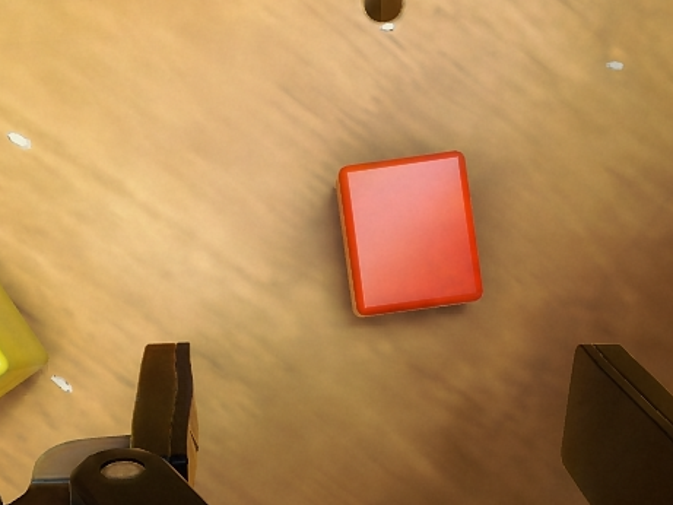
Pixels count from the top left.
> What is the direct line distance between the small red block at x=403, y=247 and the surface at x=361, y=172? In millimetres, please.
19 millimetres.
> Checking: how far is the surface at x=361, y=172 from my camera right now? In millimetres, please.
231 millimetres.
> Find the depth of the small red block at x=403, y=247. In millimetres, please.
230 millimetres.
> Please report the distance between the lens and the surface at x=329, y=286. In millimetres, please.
247 millimetres.
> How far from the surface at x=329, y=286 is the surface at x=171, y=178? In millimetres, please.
45 millimetres.
